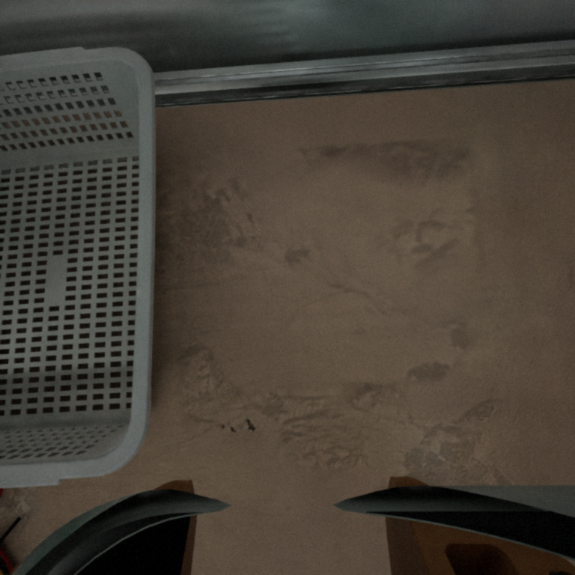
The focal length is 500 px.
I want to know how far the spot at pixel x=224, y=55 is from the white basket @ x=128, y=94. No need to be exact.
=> approx. 8 inches
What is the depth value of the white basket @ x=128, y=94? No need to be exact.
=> approx. 18 inches
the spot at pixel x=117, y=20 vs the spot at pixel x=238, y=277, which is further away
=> the spot at pixel x=117, y=20
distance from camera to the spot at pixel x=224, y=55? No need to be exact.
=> approx. 24 inches
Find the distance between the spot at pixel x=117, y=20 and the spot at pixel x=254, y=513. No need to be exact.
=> approx. 21 inches
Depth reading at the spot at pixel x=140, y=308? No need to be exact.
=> approx. 14 inches
